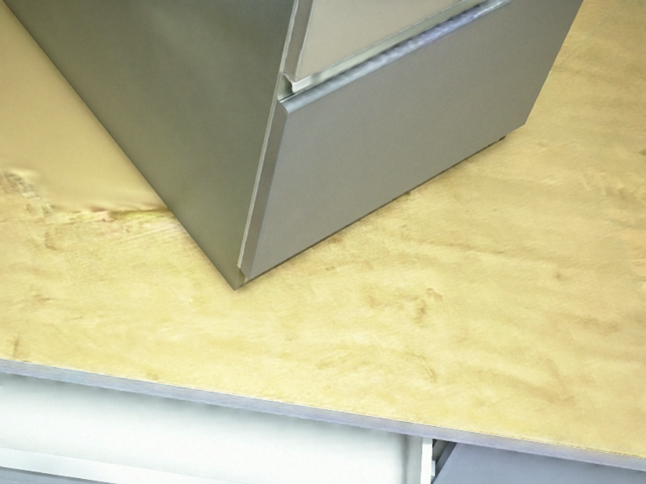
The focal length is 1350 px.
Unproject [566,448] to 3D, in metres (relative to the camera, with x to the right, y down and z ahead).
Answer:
(0.240, 0.204, 1.331)

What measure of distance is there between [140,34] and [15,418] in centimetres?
43.0

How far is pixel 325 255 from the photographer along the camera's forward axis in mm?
1402

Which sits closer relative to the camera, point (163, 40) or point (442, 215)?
point (163, 40)

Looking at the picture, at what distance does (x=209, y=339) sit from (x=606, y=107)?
0.569 meters

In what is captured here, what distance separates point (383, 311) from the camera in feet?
4.518

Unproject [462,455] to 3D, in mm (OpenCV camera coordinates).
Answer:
(146, 224, 1413)

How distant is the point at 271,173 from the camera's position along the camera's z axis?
1.173 metres

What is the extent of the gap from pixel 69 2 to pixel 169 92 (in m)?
0.179

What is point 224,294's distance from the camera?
4.451 ft

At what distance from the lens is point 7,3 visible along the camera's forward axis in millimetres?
1507

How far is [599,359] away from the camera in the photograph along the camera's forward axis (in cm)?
138.9

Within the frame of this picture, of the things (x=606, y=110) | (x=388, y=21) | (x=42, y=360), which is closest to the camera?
(x=388, y=21)

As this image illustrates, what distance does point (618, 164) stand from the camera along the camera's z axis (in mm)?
1535

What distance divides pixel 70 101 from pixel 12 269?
0.722 feet

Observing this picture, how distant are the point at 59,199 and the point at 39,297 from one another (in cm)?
11.8

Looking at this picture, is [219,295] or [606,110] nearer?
[219,295]

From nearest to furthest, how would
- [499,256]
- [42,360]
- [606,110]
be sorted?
[42,360] → [499,256] → [606,110]

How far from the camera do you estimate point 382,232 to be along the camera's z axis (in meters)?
1.430

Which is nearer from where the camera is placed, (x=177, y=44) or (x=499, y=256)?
(x=177, y=44)

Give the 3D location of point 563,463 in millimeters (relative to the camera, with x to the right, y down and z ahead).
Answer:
(251, 231, 1407)

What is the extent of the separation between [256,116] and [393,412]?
0.346 m

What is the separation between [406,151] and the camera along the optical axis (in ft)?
4.346
